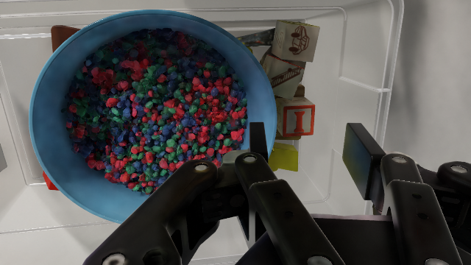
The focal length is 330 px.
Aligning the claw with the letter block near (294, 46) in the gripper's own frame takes 10 millimetres to the right and 27 millimetres up.
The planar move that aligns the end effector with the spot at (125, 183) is 134 millimetres to the left and 84 millimetres down.
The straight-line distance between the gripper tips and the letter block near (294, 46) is 131 millimetres.
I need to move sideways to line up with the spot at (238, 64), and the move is 37 millimetres to the left.
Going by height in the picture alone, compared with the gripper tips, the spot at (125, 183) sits lower.
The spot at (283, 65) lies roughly 126 millimetres from the fingertips.
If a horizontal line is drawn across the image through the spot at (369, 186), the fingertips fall above it.
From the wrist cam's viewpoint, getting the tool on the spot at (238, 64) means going up.
